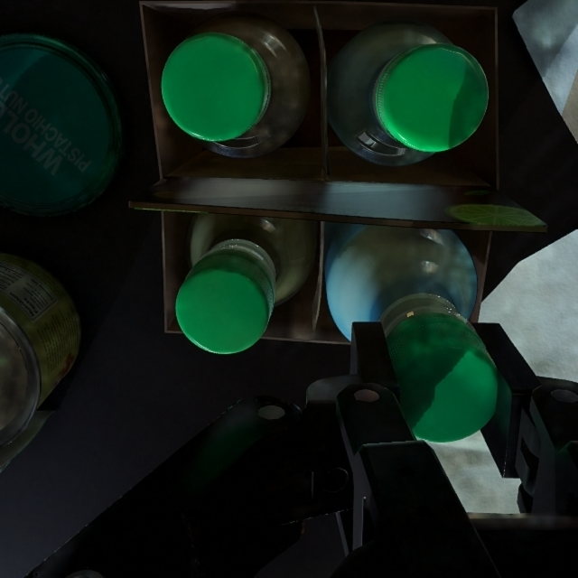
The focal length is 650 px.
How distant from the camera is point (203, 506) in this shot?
0.321 ft

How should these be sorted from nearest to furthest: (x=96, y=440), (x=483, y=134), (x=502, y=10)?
(x=483, y=134), (x=502, y=10), (x=96, y=440)

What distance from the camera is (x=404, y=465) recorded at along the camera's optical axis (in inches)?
3.83

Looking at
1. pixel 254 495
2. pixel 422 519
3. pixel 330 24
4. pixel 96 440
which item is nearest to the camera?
pixel 422 519

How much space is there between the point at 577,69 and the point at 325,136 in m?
0.167

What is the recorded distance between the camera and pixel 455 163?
263 millimetres

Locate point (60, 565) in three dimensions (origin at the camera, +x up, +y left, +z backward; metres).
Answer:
(-0.036, 0.030, -0.084)

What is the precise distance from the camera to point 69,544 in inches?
3.47

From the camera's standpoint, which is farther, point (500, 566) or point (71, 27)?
point (71, 27)

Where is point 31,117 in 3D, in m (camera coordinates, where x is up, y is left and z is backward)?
(0.083, 0.125, -0.317)

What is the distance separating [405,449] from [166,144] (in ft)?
0.520

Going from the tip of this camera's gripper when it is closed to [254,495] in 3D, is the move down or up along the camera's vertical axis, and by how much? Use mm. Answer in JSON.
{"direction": "down", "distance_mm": 21}

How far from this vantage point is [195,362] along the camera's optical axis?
360mm

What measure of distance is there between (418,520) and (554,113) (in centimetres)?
28.1

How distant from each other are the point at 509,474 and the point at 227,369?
0.775ft

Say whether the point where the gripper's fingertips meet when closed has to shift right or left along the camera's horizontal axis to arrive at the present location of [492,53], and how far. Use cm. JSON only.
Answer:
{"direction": "right", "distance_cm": 2.9}

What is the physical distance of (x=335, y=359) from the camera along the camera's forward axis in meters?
0.357

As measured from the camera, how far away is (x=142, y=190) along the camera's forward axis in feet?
1.090

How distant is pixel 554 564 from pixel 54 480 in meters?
0.352

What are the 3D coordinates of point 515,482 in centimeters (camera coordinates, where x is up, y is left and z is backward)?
(-11.0, -12.9, -37.3)

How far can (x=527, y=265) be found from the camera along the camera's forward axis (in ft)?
1.109

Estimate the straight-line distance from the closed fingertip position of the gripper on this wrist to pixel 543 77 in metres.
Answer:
0.199

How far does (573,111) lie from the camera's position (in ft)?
1.033

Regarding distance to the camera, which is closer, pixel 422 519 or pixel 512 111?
pixel 422 519

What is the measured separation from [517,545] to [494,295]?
0.868ft

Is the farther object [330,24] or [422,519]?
[330,24]

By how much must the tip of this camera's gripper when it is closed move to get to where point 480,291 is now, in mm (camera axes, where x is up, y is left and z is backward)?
(17, -31, -55)
